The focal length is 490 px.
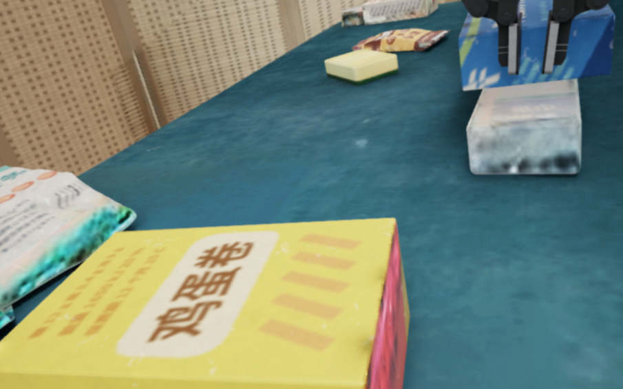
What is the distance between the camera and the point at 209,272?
0.741 feet

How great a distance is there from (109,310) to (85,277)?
0.041 metres

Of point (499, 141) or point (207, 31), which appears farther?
point (207, 31)

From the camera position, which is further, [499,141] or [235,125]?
[235,125]

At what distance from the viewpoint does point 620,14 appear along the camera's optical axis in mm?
767

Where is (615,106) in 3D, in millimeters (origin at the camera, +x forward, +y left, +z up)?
(458, -282, 82)

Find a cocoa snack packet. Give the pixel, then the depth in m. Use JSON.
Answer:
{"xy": [380, 40], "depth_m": 0.866}

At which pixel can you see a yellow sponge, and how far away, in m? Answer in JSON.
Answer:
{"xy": [345, 67], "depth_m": 0.722}

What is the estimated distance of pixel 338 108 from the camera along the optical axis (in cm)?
63.4

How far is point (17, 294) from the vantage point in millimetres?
351

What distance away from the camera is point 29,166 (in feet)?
3.948

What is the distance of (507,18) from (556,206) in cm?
12.9

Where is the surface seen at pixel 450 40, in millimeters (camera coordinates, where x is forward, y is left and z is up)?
(851, -239, 265)

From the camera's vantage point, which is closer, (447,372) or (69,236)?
(447,372)

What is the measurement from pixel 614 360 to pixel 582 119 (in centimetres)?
29.4

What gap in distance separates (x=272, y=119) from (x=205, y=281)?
0.450 m

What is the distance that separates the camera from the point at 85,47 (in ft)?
4.208

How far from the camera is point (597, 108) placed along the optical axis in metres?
0.462

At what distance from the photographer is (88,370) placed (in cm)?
18.2
